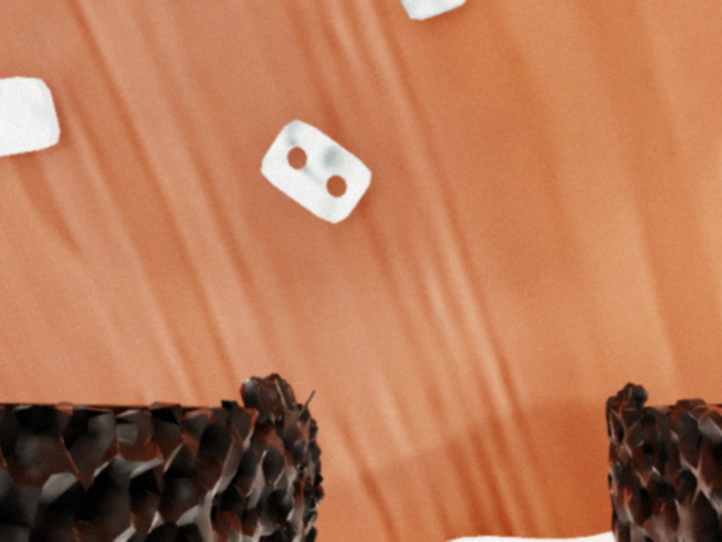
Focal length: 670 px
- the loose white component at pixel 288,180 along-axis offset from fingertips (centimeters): 4.6
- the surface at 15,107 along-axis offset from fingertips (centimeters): 4.7
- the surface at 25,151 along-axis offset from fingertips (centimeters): 4.7
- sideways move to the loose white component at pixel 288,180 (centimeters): 3.1 to the left
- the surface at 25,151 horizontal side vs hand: left
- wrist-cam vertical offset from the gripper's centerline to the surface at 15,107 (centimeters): 4.5 up
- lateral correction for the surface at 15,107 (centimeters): 7.9 to the left
